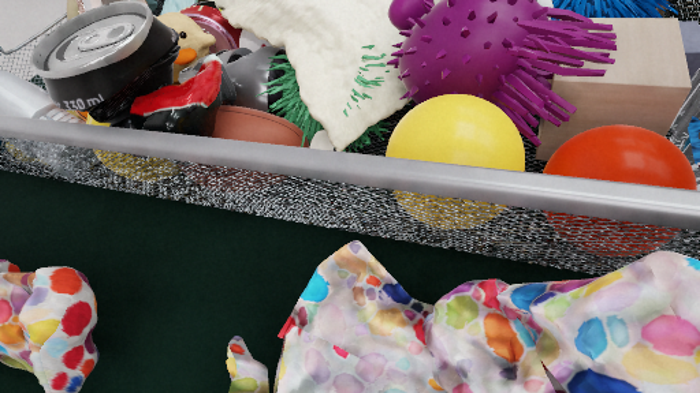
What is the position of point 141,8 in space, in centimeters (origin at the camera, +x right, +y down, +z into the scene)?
(-9.5, -8.6, 18.9)

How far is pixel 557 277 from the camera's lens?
0.580 feet

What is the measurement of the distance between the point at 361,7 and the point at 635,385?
0.705 feet

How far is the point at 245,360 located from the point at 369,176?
0.226ft

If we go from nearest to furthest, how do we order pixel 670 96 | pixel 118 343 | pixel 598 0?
pixel 670 96
pixel 118 343
pixel 598 0

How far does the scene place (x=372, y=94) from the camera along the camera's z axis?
22.2cm

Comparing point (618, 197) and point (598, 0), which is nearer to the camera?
point (618, 197)

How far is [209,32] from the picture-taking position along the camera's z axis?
28.3 cm

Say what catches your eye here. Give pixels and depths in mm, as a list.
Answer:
- mesh bin (521, 191): 113 mm

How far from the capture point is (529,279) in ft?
0.586

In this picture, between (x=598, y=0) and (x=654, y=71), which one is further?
(x=598, y=0)

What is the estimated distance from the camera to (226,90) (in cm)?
20.7

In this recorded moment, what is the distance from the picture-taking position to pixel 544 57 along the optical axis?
175 mm

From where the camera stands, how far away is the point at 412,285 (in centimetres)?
18.6

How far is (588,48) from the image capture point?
0.188 m

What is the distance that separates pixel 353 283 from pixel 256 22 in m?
0.182

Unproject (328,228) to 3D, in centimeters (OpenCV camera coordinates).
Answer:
(-1.1, 1.7, 21.5)

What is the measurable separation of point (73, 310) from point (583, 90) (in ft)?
0.729
